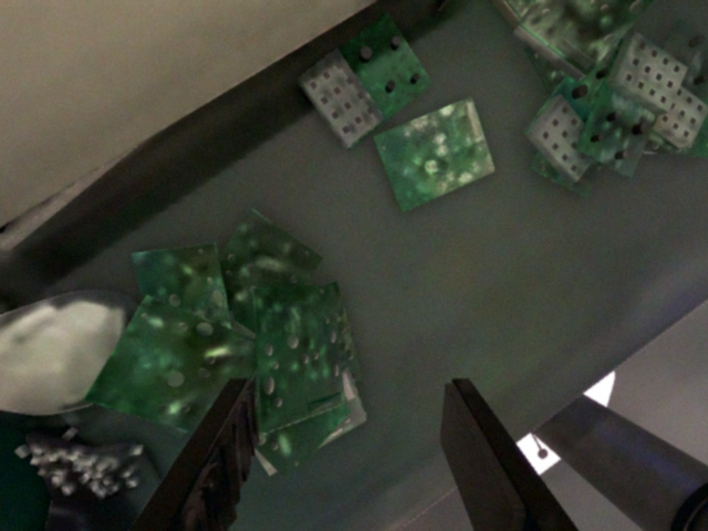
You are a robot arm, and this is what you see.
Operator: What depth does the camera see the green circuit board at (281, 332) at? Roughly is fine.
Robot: Approx. 17 cm
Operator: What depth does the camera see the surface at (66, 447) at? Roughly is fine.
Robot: Approx. 19 cm
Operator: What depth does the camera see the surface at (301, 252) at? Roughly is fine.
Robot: Approx. 19 cm
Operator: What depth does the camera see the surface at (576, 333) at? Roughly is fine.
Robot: Approx. 26 cm
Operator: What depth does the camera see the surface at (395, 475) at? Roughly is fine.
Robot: Approx. 25 cm
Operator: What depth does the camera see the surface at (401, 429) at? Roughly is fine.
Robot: Approx. 24 cm
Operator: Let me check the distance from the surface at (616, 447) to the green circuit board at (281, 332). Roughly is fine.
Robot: Approx. 59 cm
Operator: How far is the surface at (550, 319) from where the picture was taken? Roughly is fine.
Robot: Approx. 25 cm
